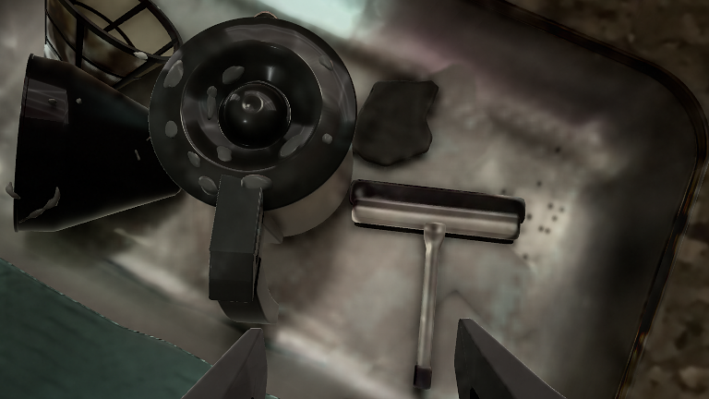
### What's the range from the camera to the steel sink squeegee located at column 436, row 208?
Approximately 17 inches

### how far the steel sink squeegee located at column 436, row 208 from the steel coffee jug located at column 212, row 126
Approximately 8 inches

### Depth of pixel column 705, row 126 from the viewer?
Approximately 13 inches

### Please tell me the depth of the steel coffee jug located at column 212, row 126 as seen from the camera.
Approximately 13 inches

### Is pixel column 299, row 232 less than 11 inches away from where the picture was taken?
Nope

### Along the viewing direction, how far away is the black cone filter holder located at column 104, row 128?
Approximately 14 inches

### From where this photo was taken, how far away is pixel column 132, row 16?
Approximately 18 inches

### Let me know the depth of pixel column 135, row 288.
Approximately 16 inches

